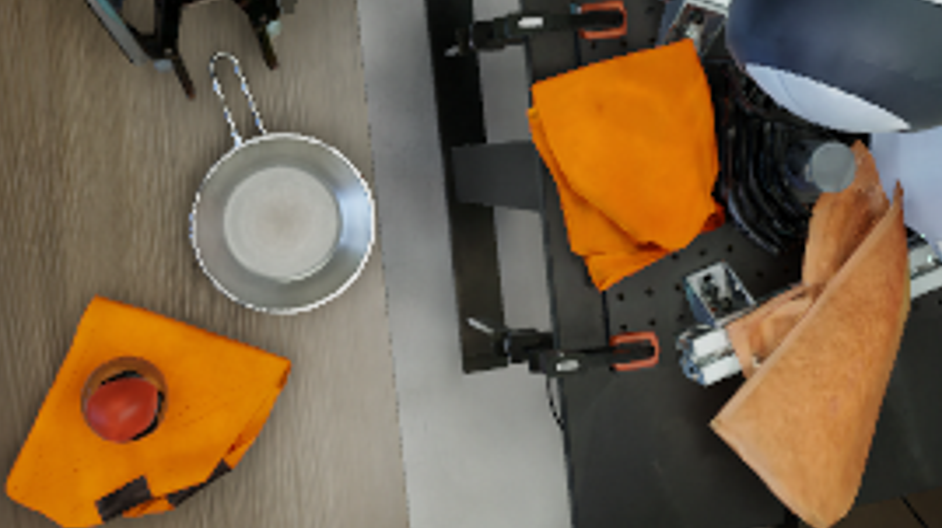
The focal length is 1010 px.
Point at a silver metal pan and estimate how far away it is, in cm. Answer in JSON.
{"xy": [288, 222], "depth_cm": 79.0}
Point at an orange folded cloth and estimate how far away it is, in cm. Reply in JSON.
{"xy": [232, 389], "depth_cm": 77.0}
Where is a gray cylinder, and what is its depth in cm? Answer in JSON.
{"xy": [810, 173], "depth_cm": 78.1}
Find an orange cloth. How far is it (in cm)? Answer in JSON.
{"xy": [639, 155], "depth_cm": 79.4}
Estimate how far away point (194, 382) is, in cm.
76.3
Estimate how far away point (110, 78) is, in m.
0.752
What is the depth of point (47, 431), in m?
0.728
